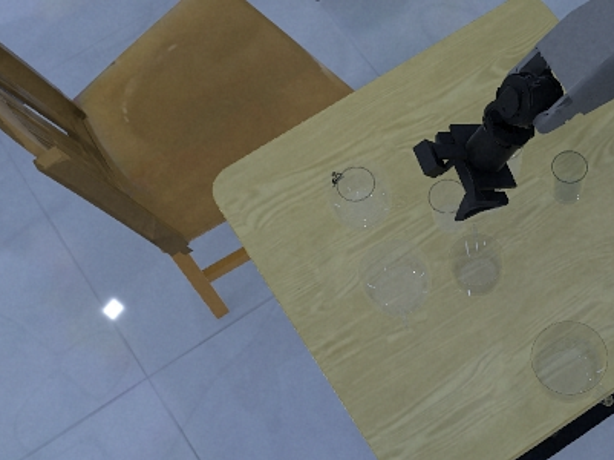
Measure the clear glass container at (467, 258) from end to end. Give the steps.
Actual size ≈ 8.7 cm
Endpoints: (454, 242), (499, 286)
Apparent size = √((499 - 454)² + (286 - 242)²) = 63 px
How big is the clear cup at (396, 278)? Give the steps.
Actual size ≈ 10.6 cm
Endpoints: (375, 309), (419, 247)
Apparent size = √((419 - 375)² + (309 - 247)²) = 76 px
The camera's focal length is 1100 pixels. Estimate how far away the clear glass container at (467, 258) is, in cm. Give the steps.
Depth = focal length × actual size / apparent size = 1100 × 8.7 / 63 = 151.9 cm
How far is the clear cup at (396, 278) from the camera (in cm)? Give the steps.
Depth = focal length × actual size / apparent size = 1100 × 10.6 / 76 = 153.4 cm
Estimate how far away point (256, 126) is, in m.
2.06
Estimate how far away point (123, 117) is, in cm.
207.8
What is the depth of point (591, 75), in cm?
130.7
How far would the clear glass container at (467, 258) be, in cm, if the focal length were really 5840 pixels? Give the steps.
Depth = focal length × actual size / apparent size = 5840 × 8.7 / 63 = 806.5 cm
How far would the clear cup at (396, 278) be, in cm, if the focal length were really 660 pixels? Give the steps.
Depth = focal length × actual size / apparent size = 660 × 10.6 / 76 = 92.1 cm
